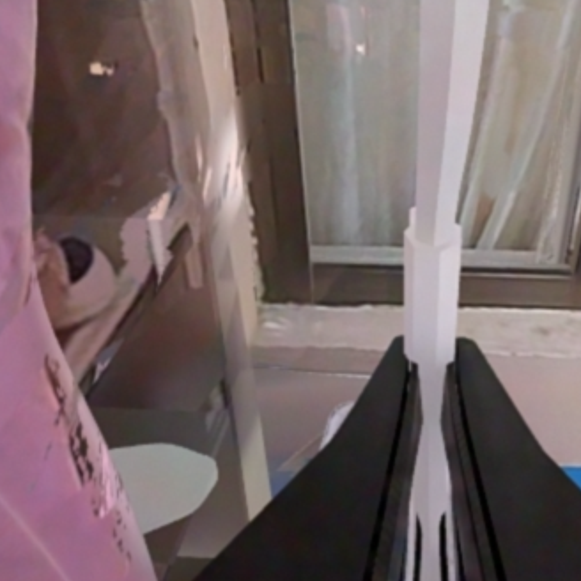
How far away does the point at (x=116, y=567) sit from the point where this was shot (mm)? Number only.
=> 481
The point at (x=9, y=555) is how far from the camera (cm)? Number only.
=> 36.0
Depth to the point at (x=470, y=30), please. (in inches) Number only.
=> 1.5
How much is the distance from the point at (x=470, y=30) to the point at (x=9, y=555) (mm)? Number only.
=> 381
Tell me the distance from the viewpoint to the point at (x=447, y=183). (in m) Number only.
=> 0.057
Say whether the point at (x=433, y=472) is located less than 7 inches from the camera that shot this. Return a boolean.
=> true
